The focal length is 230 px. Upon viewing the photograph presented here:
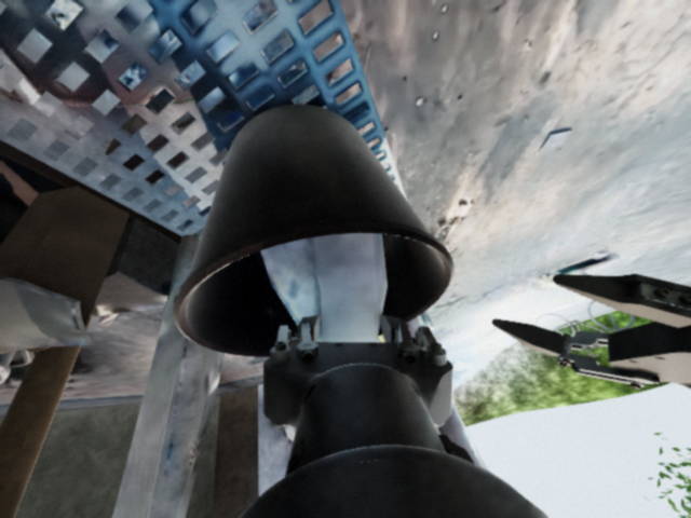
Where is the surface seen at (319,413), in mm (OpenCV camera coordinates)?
(-8, 46, 68)

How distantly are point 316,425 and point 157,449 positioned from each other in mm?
229

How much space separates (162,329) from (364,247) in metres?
0.228

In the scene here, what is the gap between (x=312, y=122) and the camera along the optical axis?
7.37 inches

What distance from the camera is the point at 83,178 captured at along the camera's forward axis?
230mm

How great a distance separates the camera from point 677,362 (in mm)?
152

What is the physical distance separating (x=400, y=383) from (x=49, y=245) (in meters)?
0.305

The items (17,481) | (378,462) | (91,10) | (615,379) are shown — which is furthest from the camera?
(17,481)

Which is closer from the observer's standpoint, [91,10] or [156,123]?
[91,10]

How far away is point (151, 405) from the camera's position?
0.672 ft

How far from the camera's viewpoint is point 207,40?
0.172 metres

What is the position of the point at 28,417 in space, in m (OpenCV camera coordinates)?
(-0.937, 0.468, 0.682)

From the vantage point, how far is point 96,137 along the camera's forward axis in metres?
0.206

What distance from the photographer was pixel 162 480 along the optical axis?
228mm

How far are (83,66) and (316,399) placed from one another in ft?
0.913

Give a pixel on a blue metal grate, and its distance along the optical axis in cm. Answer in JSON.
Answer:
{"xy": [50, 131], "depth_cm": 19.5}

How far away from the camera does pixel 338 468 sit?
0.035 meters

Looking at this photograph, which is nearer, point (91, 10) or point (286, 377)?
point (286, 377)
